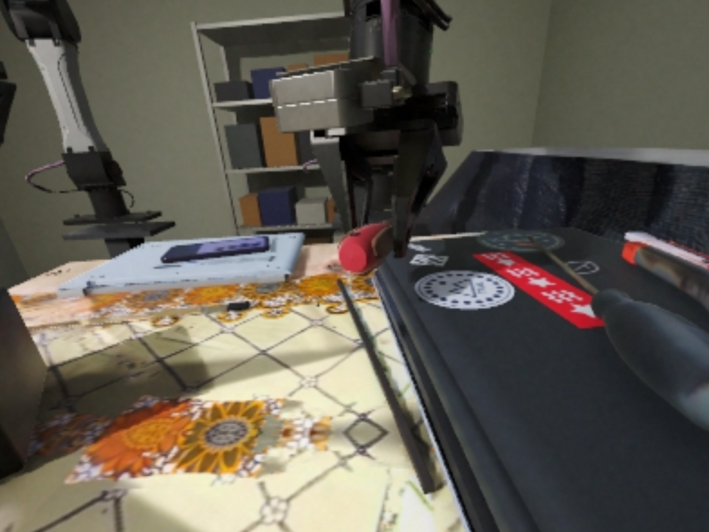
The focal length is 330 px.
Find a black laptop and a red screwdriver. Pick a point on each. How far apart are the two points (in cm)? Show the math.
Black laptop: at (453, 466), depth ≈ 16.1 cm
Red screwdriver: at (359, 246), depth ≈ 19.2 cm
Gap across the image ≈ 12.0 cm
Depth gap = 19.2 - 16.1 = 3.1 cm
Straight-line distance = √(gap across the image² + depth gap²) = √(12.0² + 3.1²) = 12.4 cm
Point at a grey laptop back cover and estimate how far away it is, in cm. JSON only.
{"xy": [141, 260], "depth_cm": 53.2}
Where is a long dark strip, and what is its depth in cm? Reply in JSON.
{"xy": [388, 395], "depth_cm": 23.6}
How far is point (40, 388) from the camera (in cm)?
26.5
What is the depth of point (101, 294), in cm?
45.9
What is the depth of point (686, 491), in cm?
10.8
